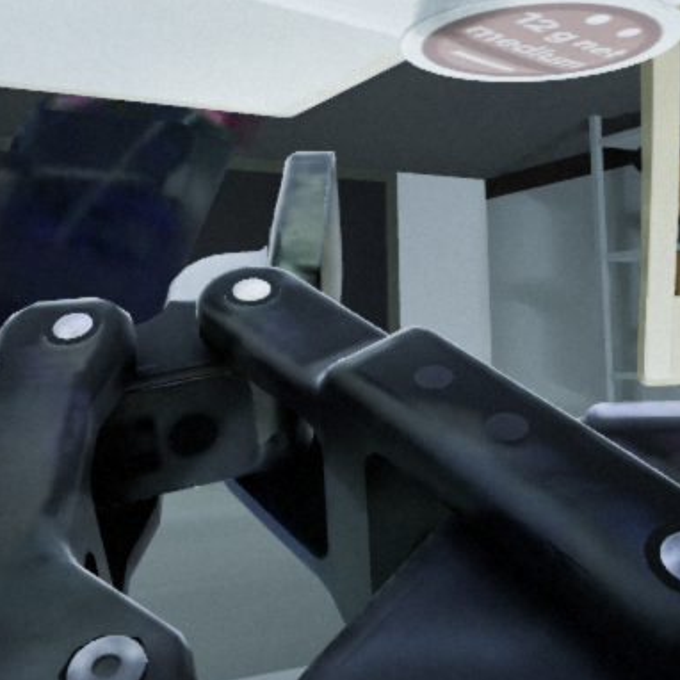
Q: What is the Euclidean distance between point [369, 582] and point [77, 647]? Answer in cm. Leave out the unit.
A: 3
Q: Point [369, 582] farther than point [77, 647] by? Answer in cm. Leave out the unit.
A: 3
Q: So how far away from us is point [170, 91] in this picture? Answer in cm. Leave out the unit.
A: 38
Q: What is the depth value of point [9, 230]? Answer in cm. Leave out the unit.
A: 157
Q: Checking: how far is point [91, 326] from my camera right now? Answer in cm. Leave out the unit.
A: 11
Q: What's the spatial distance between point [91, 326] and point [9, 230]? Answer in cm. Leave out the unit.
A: 155
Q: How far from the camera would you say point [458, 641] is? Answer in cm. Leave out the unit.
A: 7
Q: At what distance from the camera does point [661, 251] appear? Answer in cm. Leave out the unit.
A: 107
